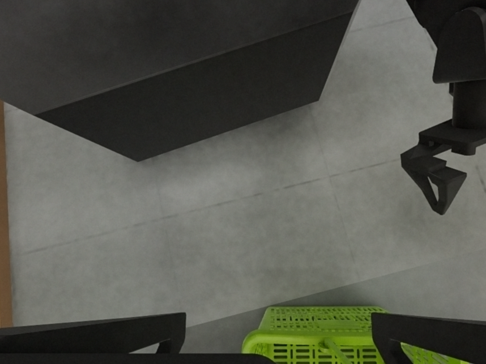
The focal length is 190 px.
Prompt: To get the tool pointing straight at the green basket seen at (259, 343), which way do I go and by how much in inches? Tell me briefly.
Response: Correction is 1.0 in to the left and 7.1 in down.

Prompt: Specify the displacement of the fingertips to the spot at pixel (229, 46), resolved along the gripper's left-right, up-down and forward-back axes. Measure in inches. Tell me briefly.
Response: You'd move 2.5 in to the left, 12.1 in up and 5.5 in forward.

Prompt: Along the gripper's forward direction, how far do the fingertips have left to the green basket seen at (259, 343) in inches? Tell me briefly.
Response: 11.2 in.

